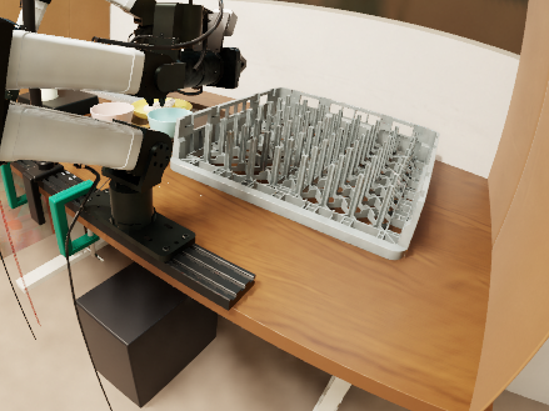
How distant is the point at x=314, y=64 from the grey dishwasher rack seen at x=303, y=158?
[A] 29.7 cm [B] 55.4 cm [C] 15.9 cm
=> [B]
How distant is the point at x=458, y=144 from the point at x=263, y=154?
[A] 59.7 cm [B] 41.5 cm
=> [A]
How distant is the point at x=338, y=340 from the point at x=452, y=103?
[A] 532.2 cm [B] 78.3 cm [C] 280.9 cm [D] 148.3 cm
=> [B]
